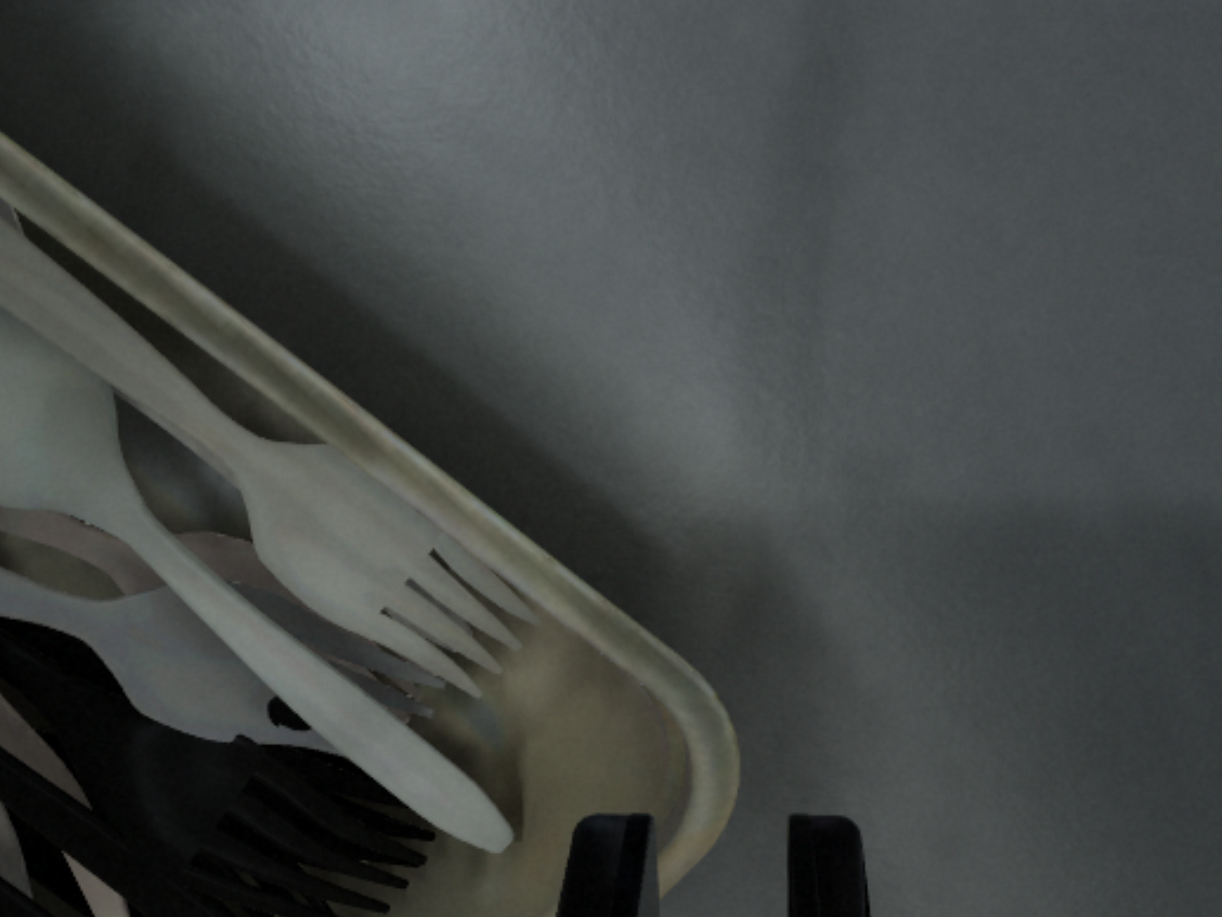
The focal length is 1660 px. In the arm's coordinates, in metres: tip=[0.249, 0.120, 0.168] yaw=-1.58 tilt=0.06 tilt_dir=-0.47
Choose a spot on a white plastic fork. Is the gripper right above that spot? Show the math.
White plastic fork: pixel (315, 544)
Going straight down, the gripper lands at: (737, 399)
Offset right in the image ≈ -0.070 m
Offset up in the image ≈ -0.020 m
Image right, in the arm's axes = (cos(yaw), sin(yaw)) = (cos(-1.58), sin(-1.58)) = (-0.009, -1.000)
Image up, in the arm's axes = (-sin(yaw), cos(yaw)) = (1.000, -0.009)
Move = offset right · image right + offset up · image up = -0.070 · (-0.009, -1.000) + (-0.020) · (1.000, -0.009) = (-0.019, 0.070) m
New position = tip + move = (0.249, 0.120) + (-0.019, 0.070) = (0.230, 0.190) m
Distance to move = √((-0.019)² + 0.070²) = 0.073 m
Lined up (within 0.02 m)? 0.073 ≥ 0.02, so no
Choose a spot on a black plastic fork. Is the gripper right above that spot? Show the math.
Black plastic fork: pixel (117, 757)
Going straight down, the gripper lands at: (737, 399)
Offset right in the image ≈ -0.106 m
Offset up in the image ≈ -0.054 m
Image right, in the arm's axes = (cos(yaw), sin(yaw)) = (cos(-1.58), sin(-1.58)) = (-0.009, -1.000)
Image up, in the arm's axes = (-sin(yaw), cos(yaw)) = (1.000, -0.009)
Move = offset right · image right + offset up · image up = -0.106 · (-0.009, -1.000) + (-0.054) · (1.000, -0.009) = (-0.053, 0.106) m
New position = tip + move = (0.249, 0.120) + (-0.053, 0.106) = (0.196, 0.226) m
Distance to move = √((-0.053)² + 0.106²) = 0.119 m
Lined up (within 0.02 m)? 0.119 ≥ 0.02, so no
